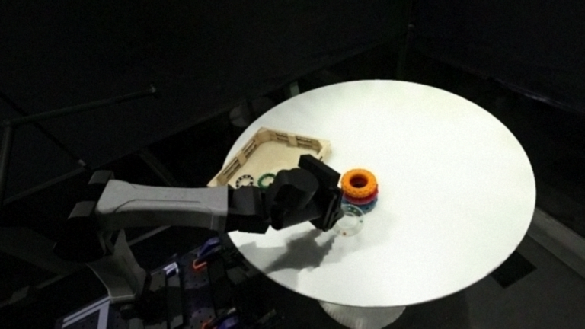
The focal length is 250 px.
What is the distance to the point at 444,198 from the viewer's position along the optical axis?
62.6cm

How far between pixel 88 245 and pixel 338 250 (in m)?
0.478

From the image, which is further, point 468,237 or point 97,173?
point 468,237

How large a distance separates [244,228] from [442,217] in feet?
1.554

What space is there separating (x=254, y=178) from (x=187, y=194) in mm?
421

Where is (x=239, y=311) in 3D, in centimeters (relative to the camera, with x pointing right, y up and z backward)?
(-13.2, -36.5, -61.6)

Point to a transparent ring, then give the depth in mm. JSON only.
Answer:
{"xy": [351, 208], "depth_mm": 585}

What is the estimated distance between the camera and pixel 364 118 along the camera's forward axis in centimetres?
91.7

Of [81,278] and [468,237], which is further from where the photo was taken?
[81,278]

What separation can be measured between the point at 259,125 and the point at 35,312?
3.120 ft

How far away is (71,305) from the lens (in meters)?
0.762

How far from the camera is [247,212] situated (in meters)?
0.412

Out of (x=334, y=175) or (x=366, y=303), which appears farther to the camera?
(x=366, y=303)

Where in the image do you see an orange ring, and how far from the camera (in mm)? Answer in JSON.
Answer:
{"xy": [373, 183], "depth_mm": 610}

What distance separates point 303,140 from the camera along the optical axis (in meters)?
0.851

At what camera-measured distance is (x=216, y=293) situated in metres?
0.691

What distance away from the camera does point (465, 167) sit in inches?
26.57

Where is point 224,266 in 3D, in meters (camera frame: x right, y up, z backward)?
(-0.206, -0.309, -0.747)

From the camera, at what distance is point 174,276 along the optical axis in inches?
28.15
